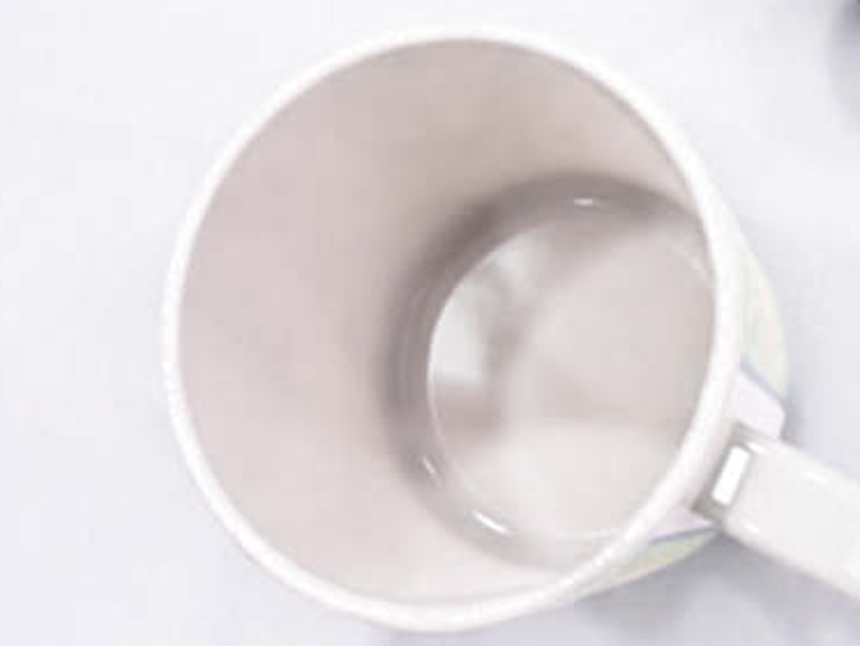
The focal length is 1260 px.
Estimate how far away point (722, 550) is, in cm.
22.9
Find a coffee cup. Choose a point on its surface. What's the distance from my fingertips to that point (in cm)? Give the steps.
Where the fingertips would meet: pixel (436, 382), depth ≈ 9.3 cm
Coffee cup: pixel (404, 363), depth ≈ 24.4 cm
Ahead = object depth − fingertip depth = 24.4 − 9.3 = 15.1 cm
Right of the fingertips ≈ -1.2 cm
Down from the fingertips ≈ 0.8 cm
Distance = √(ahead² + right² + down²) = √(15.1² + (-1.2)² + 0.8²) = 15.2 cm
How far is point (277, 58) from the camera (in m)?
0.280
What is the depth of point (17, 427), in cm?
27.6
